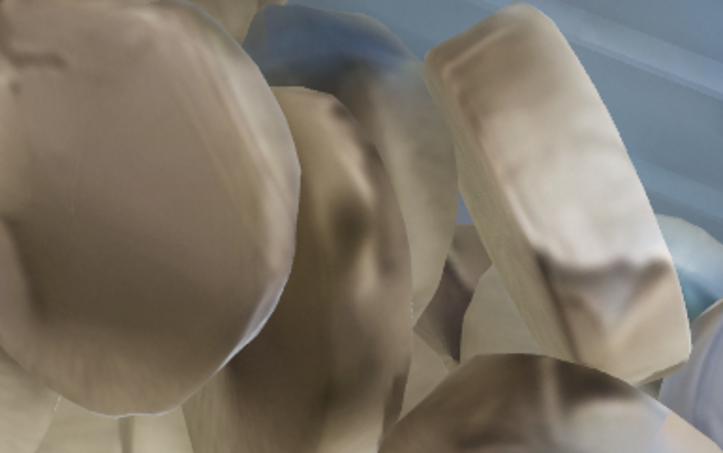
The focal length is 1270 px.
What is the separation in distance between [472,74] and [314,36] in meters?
0.049

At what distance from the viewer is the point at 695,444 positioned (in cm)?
24.0

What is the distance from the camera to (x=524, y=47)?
0.242m

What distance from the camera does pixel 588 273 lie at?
23.9 centimetres

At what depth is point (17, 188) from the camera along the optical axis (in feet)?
0.835

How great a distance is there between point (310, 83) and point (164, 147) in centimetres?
5.4

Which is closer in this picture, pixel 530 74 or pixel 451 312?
pixel 530 74

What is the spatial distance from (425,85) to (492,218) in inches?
1.29

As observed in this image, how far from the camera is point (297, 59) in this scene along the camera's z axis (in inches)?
11.19

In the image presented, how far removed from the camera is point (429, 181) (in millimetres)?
269

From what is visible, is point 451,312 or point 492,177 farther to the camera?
point 451,312

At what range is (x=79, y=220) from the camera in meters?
0.251

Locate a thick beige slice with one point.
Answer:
[599, 294]

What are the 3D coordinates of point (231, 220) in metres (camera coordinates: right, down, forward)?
(-0.024, -0.001, 0.236)

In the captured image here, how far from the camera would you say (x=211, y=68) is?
236 mm

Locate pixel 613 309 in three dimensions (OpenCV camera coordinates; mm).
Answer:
(48, 16, 242)

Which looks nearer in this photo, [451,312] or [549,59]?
[549,59]

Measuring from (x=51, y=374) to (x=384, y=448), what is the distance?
72 millimetres
